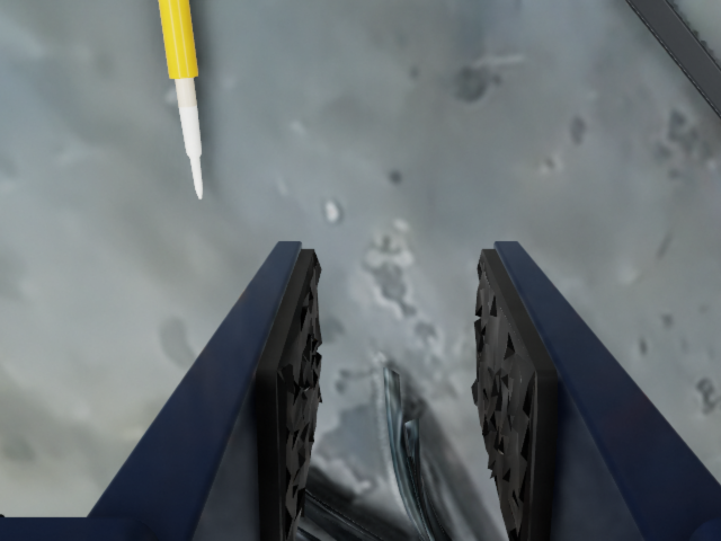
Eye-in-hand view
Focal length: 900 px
[request] What's the range from the camera to the spot at pixel [207, 449]?
[reply] About 6.8 cm.
[request] Could you estimate how far the spot at pixel [178, 95] is from the camera?
[reply] About 18.7 cm.
[request] how far the spot at pixel [512, 499] from the spot at pixel [258, 417]
[reply] About 3.1 cm.
[request] How far does the camera sit from the spot at pixel [204, 366]?
[reply] About 8.5 cm.
[request] Is the spot at pixel [512, 499] less than 20 cm away from where the picture was taken?
[reply] Yes.
